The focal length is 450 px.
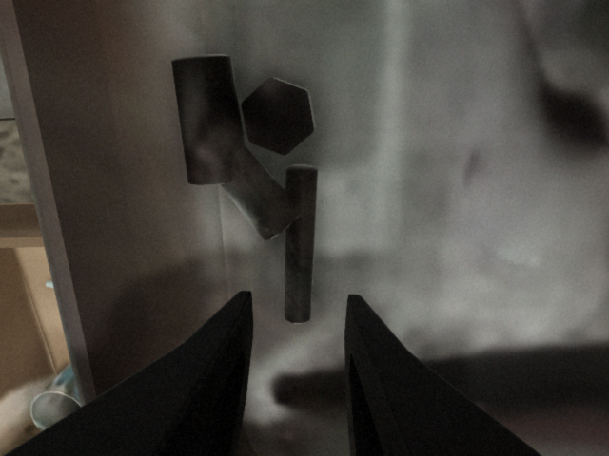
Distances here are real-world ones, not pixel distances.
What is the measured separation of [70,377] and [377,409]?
0.883m

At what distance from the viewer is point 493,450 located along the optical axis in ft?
0.173

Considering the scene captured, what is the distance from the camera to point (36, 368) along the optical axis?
0.874 meters

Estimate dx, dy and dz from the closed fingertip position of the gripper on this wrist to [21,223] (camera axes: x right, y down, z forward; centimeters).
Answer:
(-42.6, -2.8, 56.6)

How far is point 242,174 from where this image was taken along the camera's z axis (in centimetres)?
10.8

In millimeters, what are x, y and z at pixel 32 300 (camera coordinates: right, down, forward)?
(-527, 141, 876)

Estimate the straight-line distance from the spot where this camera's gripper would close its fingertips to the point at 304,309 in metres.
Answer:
0.007

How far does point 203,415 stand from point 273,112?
0.069 meters

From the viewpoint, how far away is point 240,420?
0.335 ft

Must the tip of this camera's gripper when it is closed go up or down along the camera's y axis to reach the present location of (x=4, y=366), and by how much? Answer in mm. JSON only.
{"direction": "down", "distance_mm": 224}

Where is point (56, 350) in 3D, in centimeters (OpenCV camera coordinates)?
(-49.8, 24.5, 90.7)

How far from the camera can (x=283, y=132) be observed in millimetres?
109

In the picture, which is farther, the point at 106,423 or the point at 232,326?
the point at 232,326

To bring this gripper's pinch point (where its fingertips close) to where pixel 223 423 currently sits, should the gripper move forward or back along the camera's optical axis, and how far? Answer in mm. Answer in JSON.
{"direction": "back", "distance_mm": 20}

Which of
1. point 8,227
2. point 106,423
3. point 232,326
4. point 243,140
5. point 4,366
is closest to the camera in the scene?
point 106,423

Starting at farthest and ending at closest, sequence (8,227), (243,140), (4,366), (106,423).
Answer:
1. (4,366)
2. (8,227)
3. (243,140)
4. (106,423)

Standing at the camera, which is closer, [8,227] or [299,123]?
[299,123]

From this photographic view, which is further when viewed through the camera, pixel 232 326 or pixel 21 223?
pixel 21 223

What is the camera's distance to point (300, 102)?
10.6 centimetres

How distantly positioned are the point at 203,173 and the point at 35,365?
3.127 ft

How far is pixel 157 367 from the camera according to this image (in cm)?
7.1

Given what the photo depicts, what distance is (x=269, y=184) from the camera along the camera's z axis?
111 millimetres

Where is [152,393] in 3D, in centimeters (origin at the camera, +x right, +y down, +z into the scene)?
(-2.1, 2.3, 6.3)

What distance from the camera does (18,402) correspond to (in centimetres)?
82.4

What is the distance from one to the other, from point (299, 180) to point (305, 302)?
0.112 ft

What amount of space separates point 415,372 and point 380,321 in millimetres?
22
